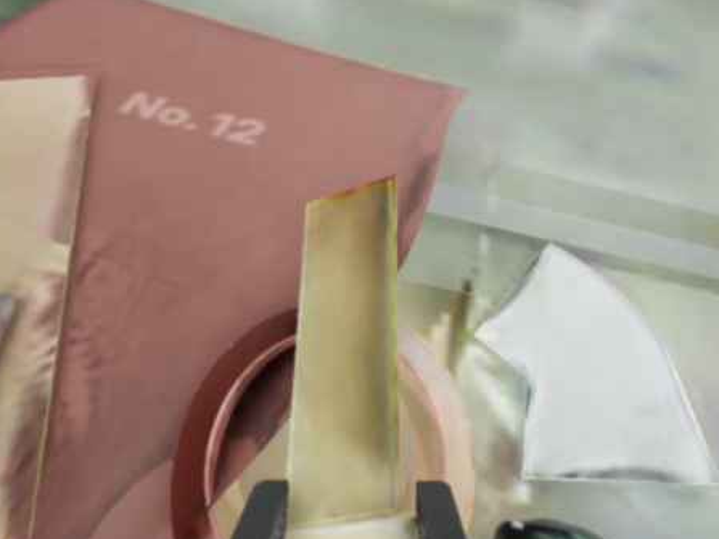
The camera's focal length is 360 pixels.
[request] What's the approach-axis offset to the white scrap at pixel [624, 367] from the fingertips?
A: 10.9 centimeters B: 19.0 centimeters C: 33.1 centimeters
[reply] A: 10.9 centimeters
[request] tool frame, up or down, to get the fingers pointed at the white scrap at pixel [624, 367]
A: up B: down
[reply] B: down
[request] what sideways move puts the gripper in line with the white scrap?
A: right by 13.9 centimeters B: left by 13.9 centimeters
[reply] A: right by 13.9 centimeters
